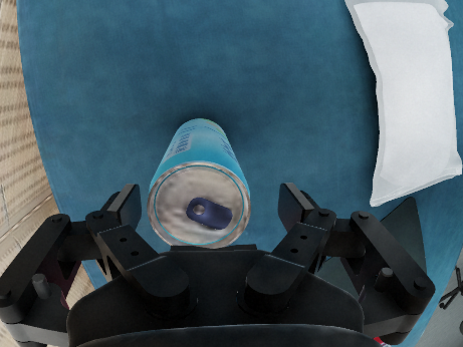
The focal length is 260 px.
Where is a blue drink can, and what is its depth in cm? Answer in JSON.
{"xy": [207, 196], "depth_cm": 13.0}
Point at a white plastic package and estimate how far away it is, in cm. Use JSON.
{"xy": [425, 105], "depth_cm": 21.0}
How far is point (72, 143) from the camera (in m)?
0.265
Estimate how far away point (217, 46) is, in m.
0.248
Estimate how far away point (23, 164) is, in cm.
43.8
